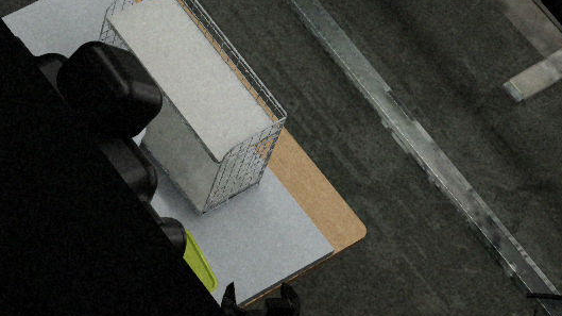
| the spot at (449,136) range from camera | 5.69 m. |
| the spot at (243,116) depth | 4.56 m. |
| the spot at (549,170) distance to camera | 5.70 m. |
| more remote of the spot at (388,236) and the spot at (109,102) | The spot at (388,236). |
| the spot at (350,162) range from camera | 5.58 m. |
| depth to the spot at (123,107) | 3.92 m. |
